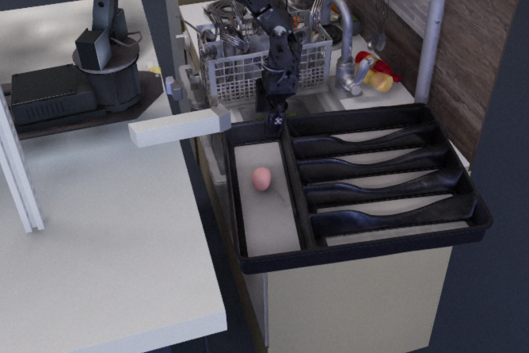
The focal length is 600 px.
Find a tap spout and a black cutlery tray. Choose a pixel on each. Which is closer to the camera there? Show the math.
Tap spout: at (347, 29), depth ~ 112.8 cm
Black cutlery tray: at (330, 193), depth ~ 93.4 cm
Depths: 93.4 < 112.8
Answer: black cutlery tray
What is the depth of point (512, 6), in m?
0.84
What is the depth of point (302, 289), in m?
1.08
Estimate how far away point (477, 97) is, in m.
0.96
